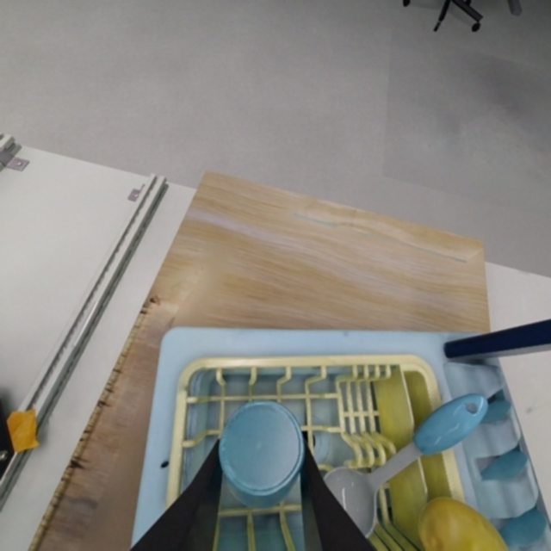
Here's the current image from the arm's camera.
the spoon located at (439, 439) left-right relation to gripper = right
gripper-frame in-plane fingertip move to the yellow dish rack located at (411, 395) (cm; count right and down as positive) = 11.3, 1.4
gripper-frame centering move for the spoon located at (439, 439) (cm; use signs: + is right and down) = 10.9, 2.1
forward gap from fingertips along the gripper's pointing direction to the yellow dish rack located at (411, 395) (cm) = 8.6
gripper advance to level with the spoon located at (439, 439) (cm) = 4.1
